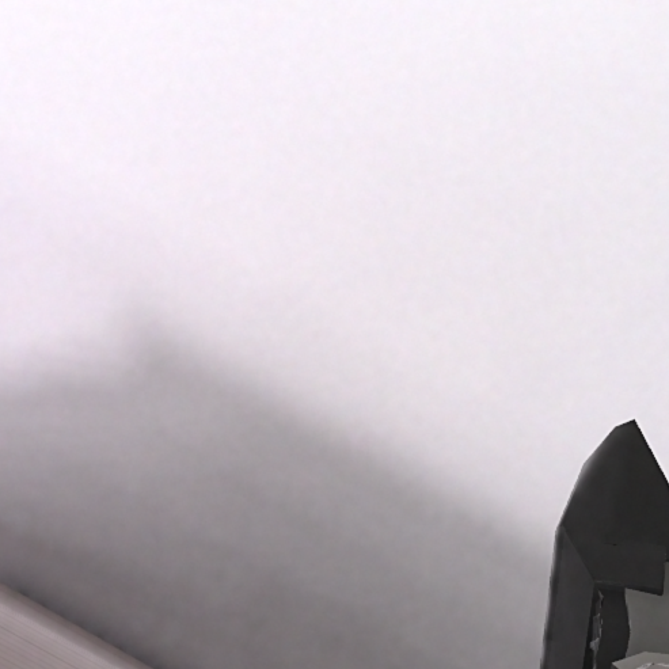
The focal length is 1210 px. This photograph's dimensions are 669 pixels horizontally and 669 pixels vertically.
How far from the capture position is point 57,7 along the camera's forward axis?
23.6cm

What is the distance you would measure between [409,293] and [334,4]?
5.7 centimetres

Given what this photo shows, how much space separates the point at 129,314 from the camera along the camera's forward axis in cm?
24.0

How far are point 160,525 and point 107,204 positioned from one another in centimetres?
6.5

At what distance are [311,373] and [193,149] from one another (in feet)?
0.162

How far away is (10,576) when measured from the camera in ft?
0.800

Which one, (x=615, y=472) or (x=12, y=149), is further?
(x=12, y=149)

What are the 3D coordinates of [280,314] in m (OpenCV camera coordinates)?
(-0.011, -0.004, 0.241)

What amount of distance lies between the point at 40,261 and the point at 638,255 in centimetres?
11.8

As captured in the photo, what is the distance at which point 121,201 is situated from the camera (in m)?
0.239

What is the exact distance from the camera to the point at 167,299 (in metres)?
0.240

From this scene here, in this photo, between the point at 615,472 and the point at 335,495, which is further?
the point at 335,495

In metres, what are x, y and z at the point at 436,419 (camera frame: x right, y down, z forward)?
(0.020, 0.017, 0.242)

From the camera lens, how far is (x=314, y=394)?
9.52 inches

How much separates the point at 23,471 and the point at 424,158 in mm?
101

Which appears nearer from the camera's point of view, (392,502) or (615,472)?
(615,472)

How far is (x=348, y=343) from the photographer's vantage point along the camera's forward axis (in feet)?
0.791

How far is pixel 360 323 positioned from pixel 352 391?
0.014 meters

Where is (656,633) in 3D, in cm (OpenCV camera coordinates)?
(2.8, 2.6, 10.3)

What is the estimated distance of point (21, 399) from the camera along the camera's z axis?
24.1 centimetres

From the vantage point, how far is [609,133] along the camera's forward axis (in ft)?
0.783
